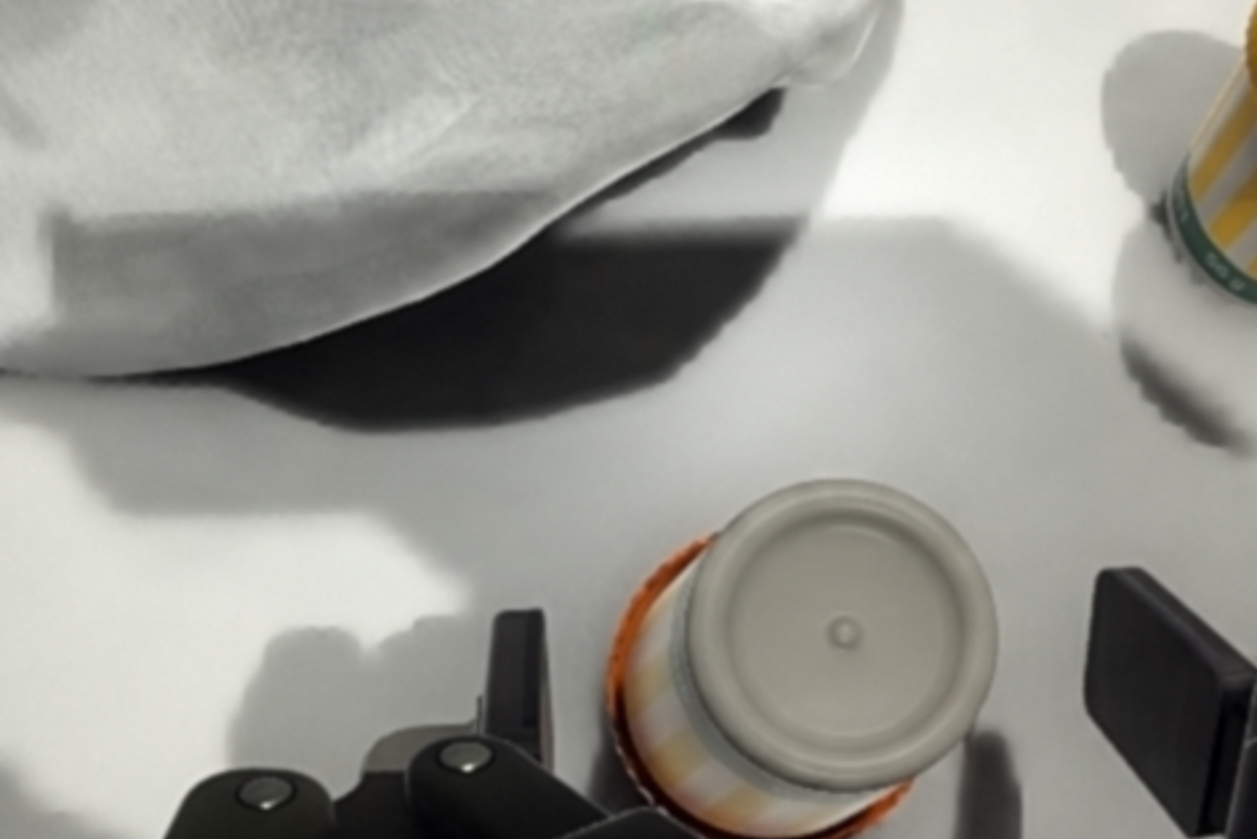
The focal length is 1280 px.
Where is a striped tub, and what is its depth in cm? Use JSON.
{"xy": [861, 584], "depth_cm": 14.8}
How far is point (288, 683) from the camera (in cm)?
19.2
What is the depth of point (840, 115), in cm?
23.8
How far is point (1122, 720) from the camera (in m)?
0.15
